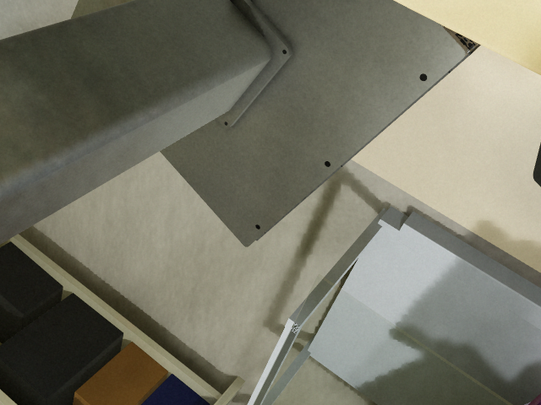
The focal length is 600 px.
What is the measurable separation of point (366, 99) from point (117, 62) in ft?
1.113

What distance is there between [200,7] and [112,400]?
4.743ft

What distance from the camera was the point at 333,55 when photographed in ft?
2.657

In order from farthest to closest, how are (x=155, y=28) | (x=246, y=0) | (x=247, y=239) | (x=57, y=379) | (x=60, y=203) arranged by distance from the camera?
1. (x=57, y=379)
2. (x=247, y=239)
3. (x=246, y=0)
4. (x=155, y=28)
5. (x=60, y=203)

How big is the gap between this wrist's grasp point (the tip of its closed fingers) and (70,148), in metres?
0.519

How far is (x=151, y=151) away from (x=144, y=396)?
1.353 metres

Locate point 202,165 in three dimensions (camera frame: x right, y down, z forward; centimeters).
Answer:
(-11.9, -6.4, 103.8)

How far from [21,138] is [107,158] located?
0.123m

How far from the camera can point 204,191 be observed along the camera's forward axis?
41.92 inches

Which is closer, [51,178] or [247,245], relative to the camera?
[51,178]

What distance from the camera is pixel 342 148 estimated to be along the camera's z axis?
2.854ft

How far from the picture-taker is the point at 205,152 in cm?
101.9

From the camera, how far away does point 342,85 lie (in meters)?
0.823

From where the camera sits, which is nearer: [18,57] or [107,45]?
[18,57]

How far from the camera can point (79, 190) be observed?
675 mm

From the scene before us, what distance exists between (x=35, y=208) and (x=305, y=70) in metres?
0.422

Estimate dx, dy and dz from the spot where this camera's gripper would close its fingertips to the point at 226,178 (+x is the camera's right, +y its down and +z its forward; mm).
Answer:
(-67, -31, 934)

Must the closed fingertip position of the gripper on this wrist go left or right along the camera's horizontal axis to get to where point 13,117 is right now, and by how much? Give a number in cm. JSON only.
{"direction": "left", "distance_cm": 23.3}

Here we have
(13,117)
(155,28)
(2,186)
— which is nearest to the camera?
(2,186)

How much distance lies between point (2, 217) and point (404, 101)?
50.8 centimetres

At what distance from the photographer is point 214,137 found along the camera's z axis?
99.3cm

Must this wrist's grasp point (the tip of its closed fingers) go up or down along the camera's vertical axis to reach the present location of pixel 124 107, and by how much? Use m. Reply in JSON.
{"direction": "up", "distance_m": 0.091}

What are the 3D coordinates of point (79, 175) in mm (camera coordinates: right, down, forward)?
(-204, -29, 632)

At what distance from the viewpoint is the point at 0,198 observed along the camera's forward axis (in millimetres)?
515

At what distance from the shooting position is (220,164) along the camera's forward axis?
1.013 metres

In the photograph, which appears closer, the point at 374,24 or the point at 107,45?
the point at 107,45

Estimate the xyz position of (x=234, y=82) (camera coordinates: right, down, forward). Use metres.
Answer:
(-0.049, -0.163, 0.804)
